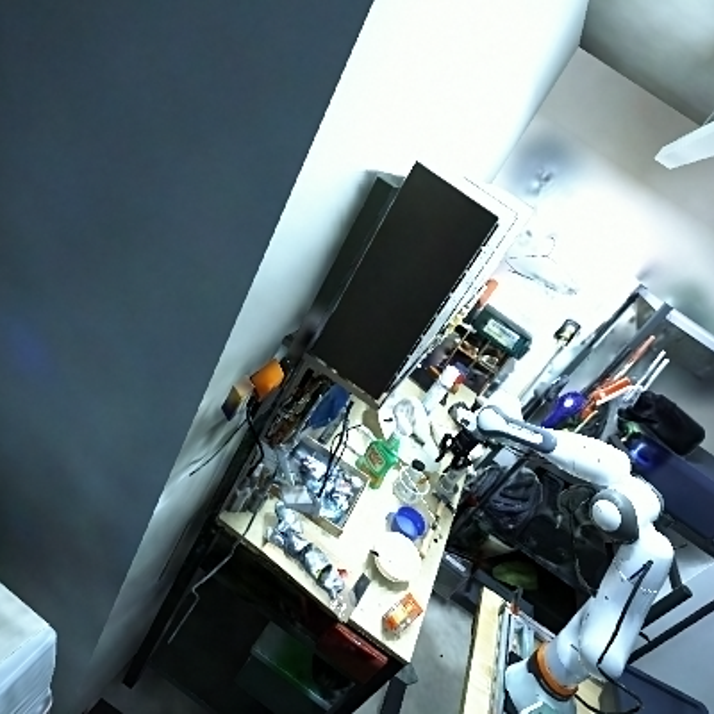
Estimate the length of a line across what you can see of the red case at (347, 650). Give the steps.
Actual span ≈ 16.5 cm
Edge pixels: (323, 632), (376, 672)
Span in the image = √((376 - 323)² + (672 - 632)²) = 66 px
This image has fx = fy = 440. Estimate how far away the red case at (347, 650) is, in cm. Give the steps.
Distance = focal length · actual span / span in the image = 440 · 16.5 / 66 = 110.0 cm
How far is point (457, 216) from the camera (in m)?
0.702
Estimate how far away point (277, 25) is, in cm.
49.1
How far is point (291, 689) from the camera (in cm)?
138.9
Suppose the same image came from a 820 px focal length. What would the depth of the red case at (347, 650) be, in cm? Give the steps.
Distance = focal length · actual span / span in the image = 820 · 16.5 / 66 = 205.0 cm
